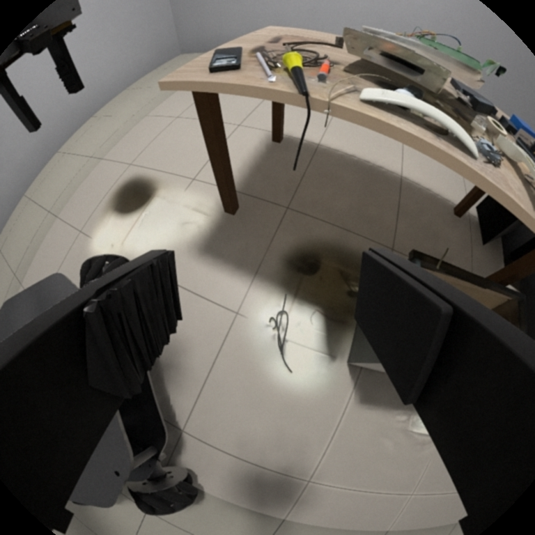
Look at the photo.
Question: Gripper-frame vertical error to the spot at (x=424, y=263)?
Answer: Down by 8.1 cm.

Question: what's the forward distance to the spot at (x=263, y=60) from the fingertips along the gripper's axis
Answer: Around 32.9 cm.

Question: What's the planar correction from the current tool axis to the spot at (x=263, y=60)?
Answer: Left by 1.1 cm / up by 29.0 cm.

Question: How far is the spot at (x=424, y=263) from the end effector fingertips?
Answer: Around 43.9 cm.

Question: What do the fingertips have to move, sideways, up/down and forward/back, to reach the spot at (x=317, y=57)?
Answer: Right by 8.5 cm / up by 29.9 cm / forward by 32.1 cm.

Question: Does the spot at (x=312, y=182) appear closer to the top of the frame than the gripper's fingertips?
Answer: Yes.

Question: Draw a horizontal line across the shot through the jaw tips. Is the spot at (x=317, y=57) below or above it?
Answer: Above.

